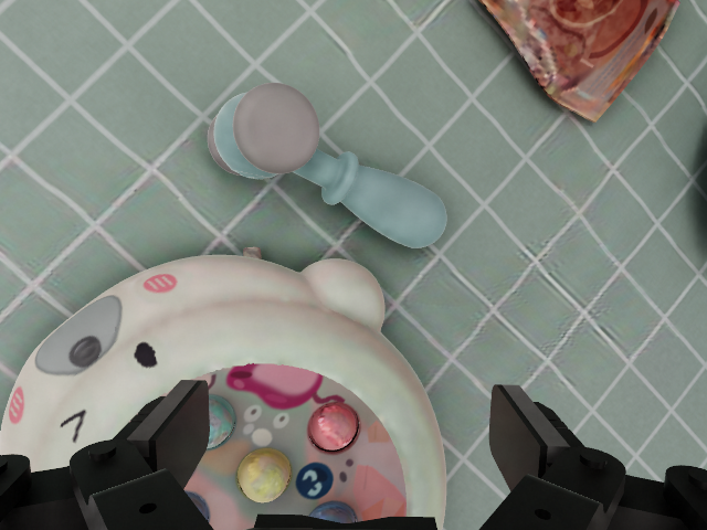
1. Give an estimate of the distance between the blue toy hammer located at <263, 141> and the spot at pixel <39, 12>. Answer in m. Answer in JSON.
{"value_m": 0.143}
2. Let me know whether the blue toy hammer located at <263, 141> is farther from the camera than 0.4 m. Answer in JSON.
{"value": false}
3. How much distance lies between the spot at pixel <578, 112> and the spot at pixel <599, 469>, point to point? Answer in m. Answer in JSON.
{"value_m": 0.240}
